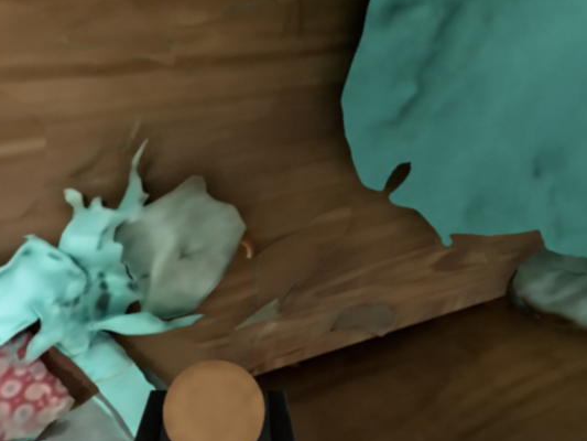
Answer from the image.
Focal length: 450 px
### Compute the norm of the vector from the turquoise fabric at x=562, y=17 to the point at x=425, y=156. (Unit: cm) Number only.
7.5

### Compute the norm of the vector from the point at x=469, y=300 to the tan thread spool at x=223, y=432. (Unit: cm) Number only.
33.1

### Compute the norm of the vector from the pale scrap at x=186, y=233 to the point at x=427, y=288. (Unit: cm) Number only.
21.2

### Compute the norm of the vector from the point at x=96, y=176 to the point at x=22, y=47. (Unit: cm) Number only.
5.0

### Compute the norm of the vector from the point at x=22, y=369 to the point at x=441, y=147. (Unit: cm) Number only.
22.2

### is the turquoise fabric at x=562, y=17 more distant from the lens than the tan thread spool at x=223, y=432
yes

